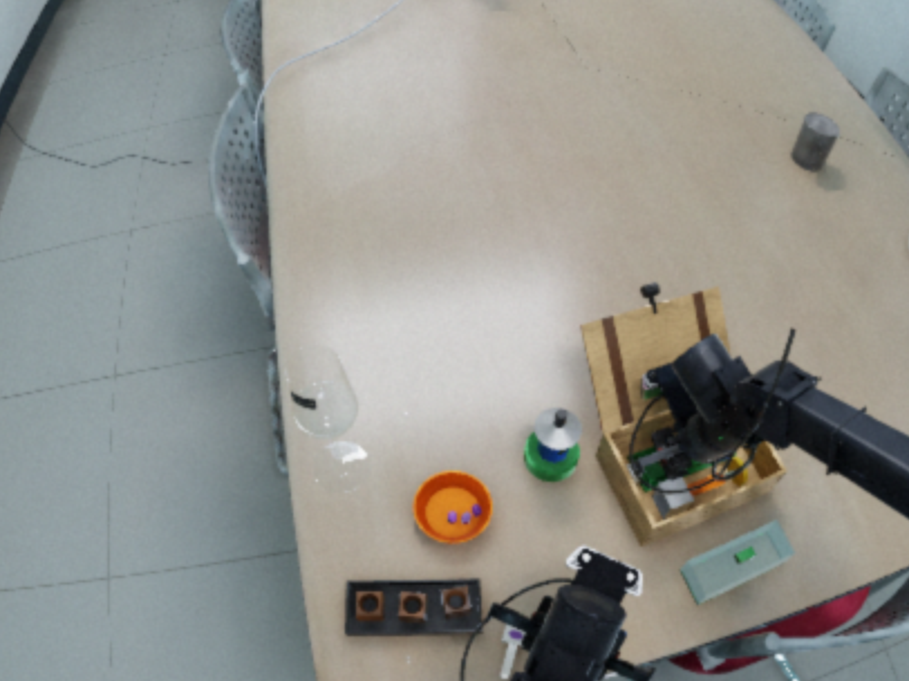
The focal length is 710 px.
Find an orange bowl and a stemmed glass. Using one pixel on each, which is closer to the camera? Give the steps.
Orange bowl: at (442, 489), depth ≈ 87.8 cm
Stemmed glass: at (330, 413), depth ≈ 72.7 cm
Comparison: 72.7 < 87.8
Closer: stemmed glass
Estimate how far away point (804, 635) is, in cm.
106.8
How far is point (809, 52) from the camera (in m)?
1.583
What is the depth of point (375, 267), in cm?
108.8
